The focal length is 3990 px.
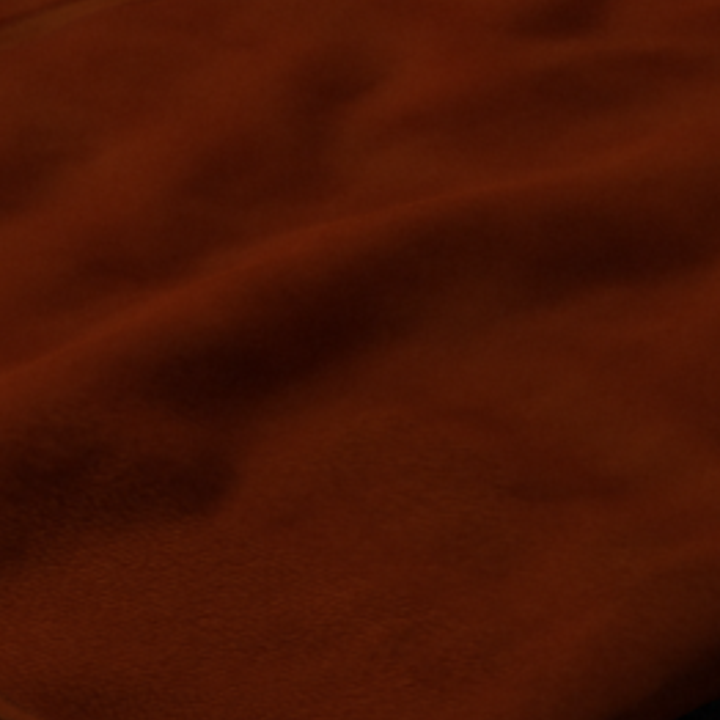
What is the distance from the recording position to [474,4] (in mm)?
782

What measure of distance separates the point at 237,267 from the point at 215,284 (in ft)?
0.074

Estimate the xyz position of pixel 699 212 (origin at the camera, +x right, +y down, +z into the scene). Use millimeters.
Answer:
(59, -25, 691)

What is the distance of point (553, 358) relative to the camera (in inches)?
25.51

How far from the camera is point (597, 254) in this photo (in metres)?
0.676

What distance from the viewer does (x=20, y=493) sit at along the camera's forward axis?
1.973 feet

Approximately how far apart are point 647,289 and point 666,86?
8.6 cm

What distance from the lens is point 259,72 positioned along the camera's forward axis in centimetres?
75.1

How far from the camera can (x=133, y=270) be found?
2.236 ft

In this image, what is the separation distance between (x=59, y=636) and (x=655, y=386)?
11.6 cm

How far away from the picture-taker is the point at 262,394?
2.095 ft

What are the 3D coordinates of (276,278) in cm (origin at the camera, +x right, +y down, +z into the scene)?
(-1.4, -1.3, 65.9)

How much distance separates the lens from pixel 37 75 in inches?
29.72
